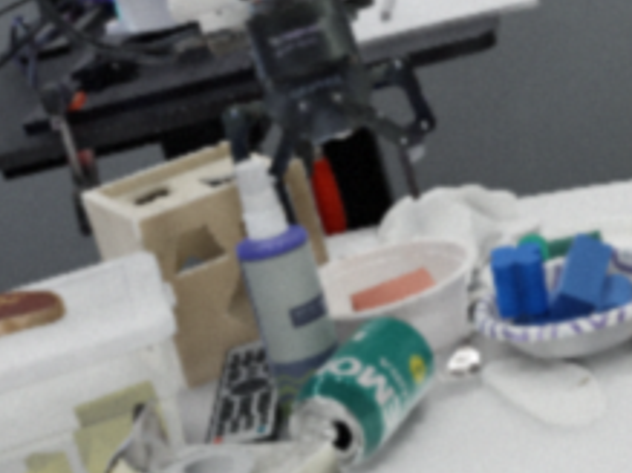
<question>Along the viewing direction, how far away is point column 217, row 108?
[A] 1.9 meters [B] 0.6 meters [C] 1.0 meters</question>
<answer>[A]</answer>
<question>Compute the depth of the clear storage box seen at column 59, row 462 in camera coordinates.
[A] 0.3 meters [B] 0.8 meters [C] 1.4 meters [D] 0.5 meters</question>
<answer>[C]</answer>
<question>From the camera, how far is point column 584, row 376?
[A] 0.9 meters [B] 1.4 meters</question>
<answer>[B]</answer>
<question>How far would I have to move to get from the spray bottle seen at column 304, row 304 to the clear storage box seen at column 59, row 462 in a straight line?
[A] 0.3 meters [B] 0.2 meters</question>
<answer>[B]</answer>
<question>What's the z-distance of the green can seen at column 388, row 382 from the camera?
[A] 0.4 meters [B] 1.3 meters [C] 0.7 meters [D] 2.5 meters</question>
<answer>[B]</answer>
<question>What's the depth of point column 350, row 160 in this frame?
[A] 6.0 meters [B] 1.3 meters [C] 2.8 meters</question>
<answer>[C]</answer>
<question>What's the camera-distance offset of point column 575, row 177 beyond the spray bottle seen at column 304, row 304?
[A] 2.0 meters [B] 3.8 meters [C] 7.3 meters [D] 1.0 meters</question>
<answer>[A]</answer>
<question>Say the depth of point column 538, row 408.
[A] 1.3 meters [B] 0.9 meters</question>
<answer>[A]</answer>
